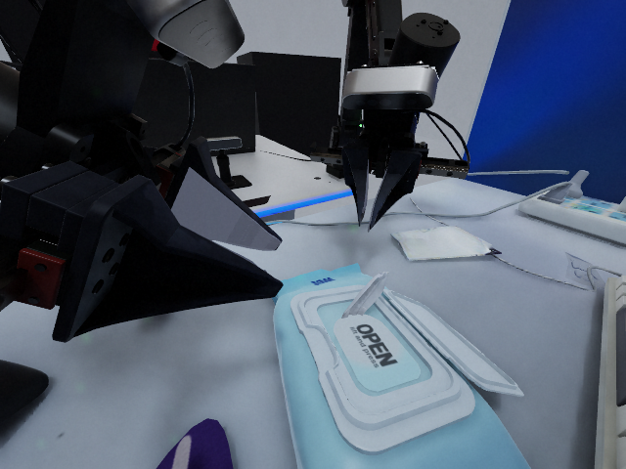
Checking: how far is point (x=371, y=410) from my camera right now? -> about 0.117 metres
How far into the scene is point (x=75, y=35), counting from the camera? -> about 0.074 metres
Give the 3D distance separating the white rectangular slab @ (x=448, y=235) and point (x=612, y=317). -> about 0.174 metres
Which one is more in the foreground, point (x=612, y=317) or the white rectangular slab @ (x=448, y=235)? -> point (x=612, y=317)
